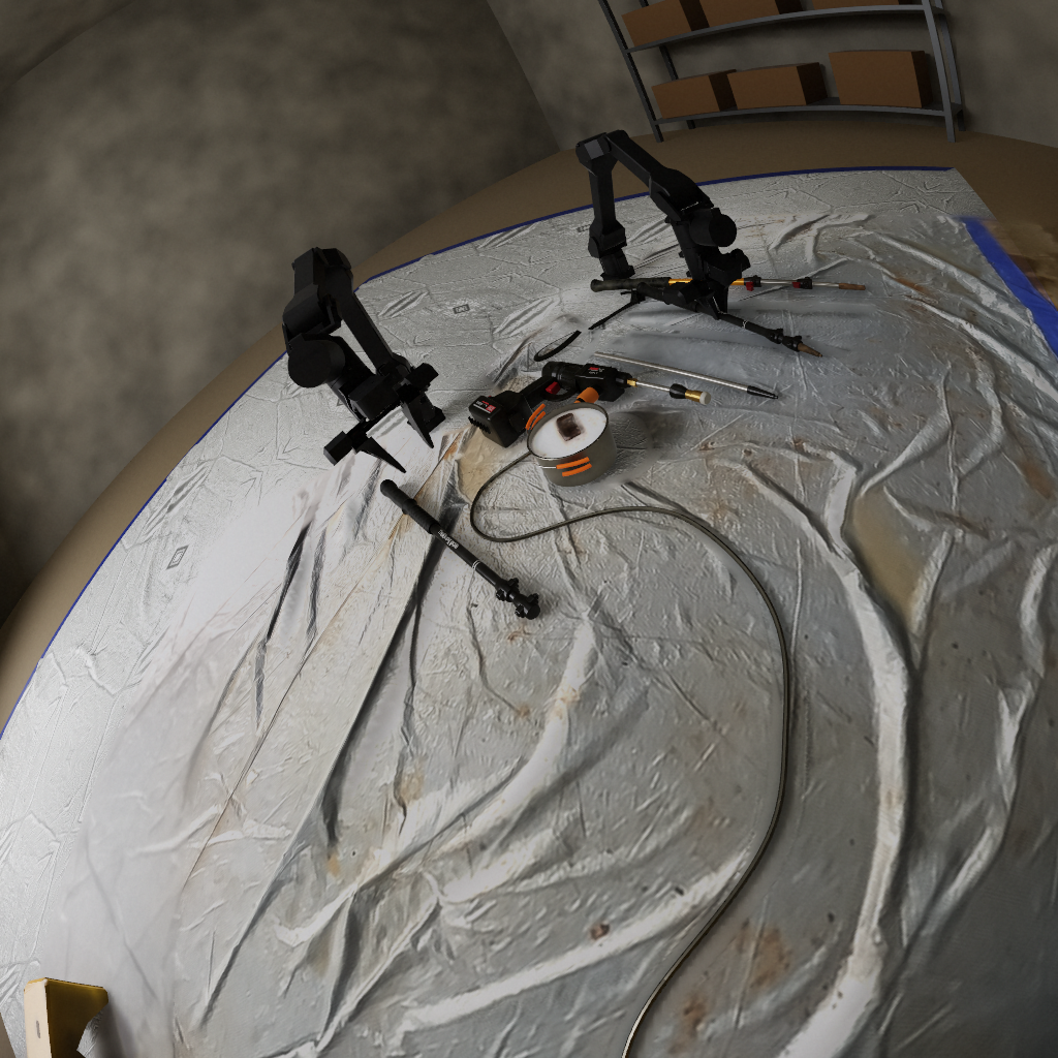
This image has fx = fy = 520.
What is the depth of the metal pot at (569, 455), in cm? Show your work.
Actual size ≈ 12.8 cm
Edges: (526, 447), (614, 442)
Apparent size = √((614 − 526)² + (447 − 442)²) = 88 px
Distance from the camera = focal length × actual size ÷ apparent size = 520 × 12.8 ÷ 88 = 75.6 cm
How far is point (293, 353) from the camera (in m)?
0.54
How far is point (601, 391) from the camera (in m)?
0.84
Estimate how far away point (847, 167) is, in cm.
127.1
